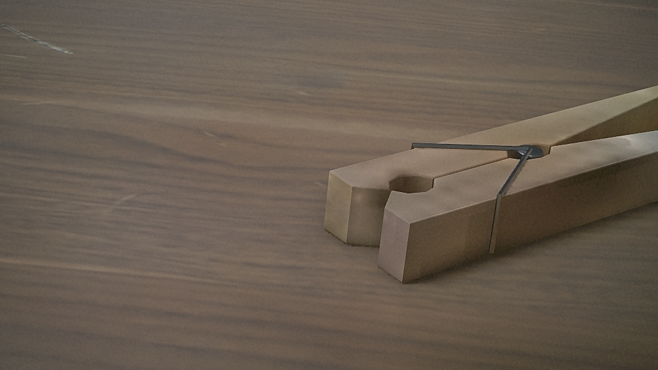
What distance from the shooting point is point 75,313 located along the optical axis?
317 millimetres

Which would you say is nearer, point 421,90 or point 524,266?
point 524,266

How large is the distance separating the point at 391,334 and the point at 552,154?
0.094 m

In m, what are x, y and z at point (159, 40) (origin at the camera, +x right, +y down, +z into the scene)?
(-0.066, -0.056, 0.496)

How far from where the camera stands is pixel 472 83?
19.08 inches

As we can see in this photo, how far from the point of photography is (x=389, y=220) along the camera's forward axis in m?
0.343

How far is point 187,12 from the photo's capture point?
529 millimetres

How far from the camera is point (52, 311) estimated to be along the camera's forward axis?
31.7 cm

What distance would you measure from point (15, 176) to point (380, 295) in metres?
0.120

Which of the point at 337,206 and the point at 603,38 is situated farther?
the point at 603,38

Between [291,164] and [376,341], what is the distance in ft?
0.333

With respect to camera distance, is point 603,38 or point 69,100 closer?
point 69,100

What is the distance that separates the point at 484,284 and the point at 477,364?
0.040 metres

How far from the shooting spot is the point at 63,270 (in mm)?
336

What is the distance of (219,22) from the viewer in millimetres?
522

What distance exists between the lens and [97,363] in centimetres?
29.9

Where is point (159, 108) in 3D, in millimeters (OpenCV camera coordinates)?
(-58, -26, 437)

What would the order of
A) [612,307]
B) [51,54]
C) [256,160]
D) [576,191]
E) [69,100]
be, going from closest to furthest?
[612,307], [576,191], [256,160], [69,100], [51,54]

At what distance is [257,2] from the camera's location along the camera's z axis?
549 millimetres

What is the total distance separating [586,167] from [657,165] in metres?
0.032

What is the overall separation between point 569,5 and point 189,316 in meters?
0.322

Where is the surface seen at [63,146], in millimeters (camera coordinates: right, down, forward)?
(-84, -12, 403)

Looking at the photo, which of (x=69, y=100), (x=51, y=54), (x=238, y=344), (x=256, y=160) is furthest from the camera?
(x=51, y=54)
